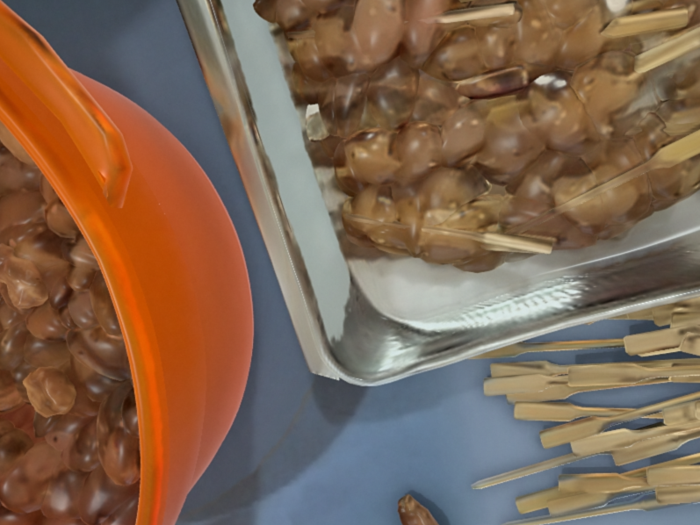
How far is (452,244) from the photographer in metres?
0.257

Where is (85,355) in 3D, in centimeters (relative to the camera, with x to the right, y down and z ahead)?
(-13.2, 4.7, 27.5)

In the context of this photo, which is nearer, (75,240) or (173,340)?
(173,340)

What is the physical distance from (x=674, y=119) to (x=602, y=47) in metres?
0.044

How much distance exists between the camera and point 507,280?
0.918ft

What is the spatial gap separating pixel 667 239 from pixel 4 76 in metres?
0.279

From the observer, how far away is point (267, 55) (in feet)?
0.877

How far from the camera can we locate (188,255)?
0.221 meters

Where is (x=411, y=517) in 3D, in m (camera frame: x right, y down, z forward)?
(0.034, 0.141, 0.298)

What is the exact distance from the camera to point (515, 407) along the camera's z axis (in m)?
0.284

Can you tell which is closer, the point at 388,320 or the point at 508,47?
the point at 508,47

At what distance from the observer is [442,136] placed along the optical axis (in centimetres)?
25.1

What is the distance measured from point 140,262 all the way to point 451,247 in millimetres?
141

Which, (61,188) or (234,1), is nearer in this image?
(61,188)

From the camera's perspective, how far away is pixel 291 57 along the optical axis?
282 millimetres

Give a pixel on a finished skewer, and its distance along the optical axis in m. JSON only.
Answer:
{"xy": [601, 187], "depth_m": 0.238}

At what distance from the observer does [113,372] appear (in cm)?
27.7

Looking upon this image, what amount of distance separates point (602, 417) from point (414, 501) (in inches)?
4.33
